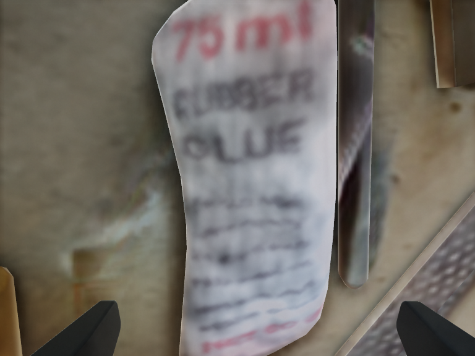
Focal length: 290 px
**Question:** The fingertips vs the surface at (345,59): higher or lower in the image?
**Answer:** lower

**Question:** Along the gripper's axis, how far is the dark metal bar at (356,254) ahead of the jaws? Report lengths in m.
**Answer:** 0.029 meters

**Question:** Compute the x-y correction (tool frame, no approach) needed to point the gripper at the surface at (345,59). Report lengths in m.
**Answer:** right by 0.029 meters, up by 0.068 meters

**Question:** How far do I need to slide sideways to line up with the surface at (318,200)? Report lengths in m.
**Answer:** right by 0.017 meters

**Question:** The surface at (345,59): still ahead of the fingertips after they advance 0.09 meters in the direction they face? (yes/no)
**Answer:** no

